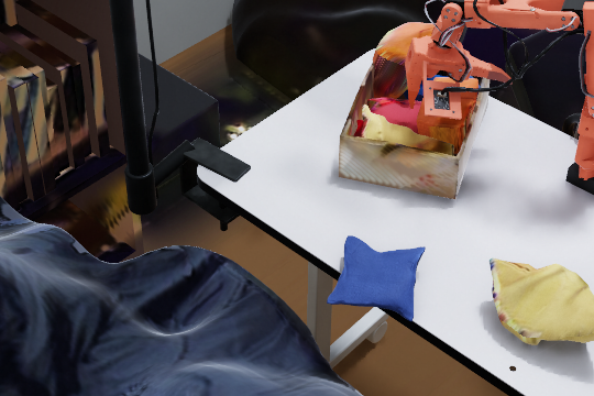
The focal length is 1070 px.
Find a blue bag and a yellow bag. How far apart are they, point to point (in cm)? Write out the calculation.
Blue bag: pixel (392, 272), depth ~ 118.9 cm
Yellow bag: pixel (532, 319), depth ~ 111.7 cm
Offset in the image plane ~ 14.3 cm
Depth offset = 118.9 - 111.7 = 7.2 cm
Straight-line distance = sqrt(offset in the image plane**2 + depth offset**2) = sqrt(14.3**2 + 7.2**2) = 16.0 cm
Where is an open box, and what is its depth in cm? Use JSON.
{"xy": [447, 171], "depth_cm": 129.7}
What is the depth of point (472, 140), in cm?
135.2
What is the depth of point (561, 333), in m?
1.100
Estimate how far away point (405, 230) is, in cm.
127.9
